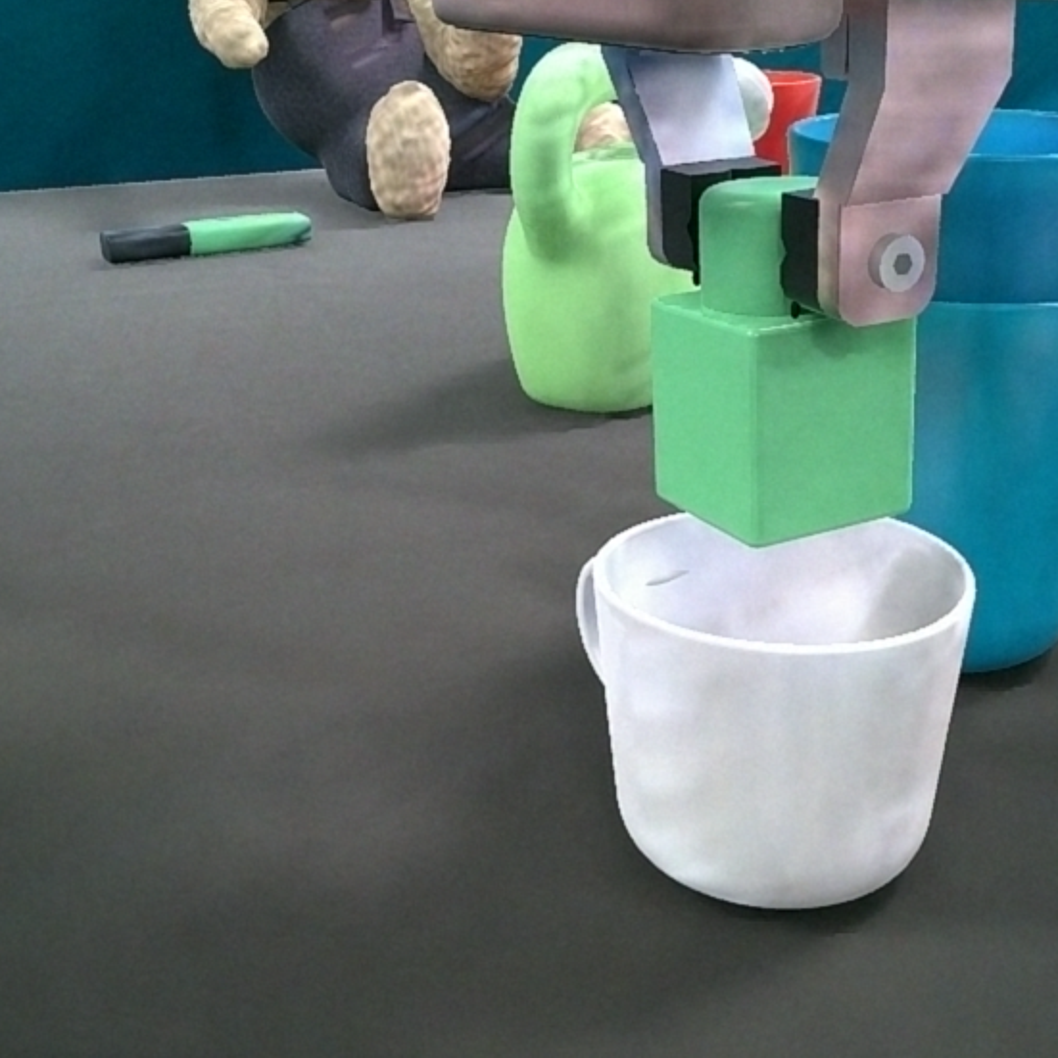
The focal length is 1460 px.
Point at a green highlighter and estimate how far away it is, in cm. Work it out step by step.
Location: (256, 235)
Endpoints: (190, 239), (310, 225)
Size in pixels = sqrt((310 - 190)^2 + (239 - 225)^2) = 121 px
Physical size ≈ 6.4 cm
Distance from the camera = focal length * physical size / size in pixels = 1460 * 6.4 / 121 = 77.2 cm
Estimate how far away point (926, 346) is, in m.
0.283
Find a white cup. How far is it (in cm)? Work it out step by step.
Location: (813, 793)
Endpoints: (606, 708), (950, 714)
Size in pixels = sqrt((950 - 606)^2 + (714 - 708)^2) = 344 px
Physical size ≈ 5.6 cm
Distance from the camera = focal length * physical size / size in pixels = 1460 * 5.6 / 344 = 23.8 cm
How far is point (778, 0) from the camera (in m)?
0.165
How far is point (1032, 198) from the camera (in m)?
0.269
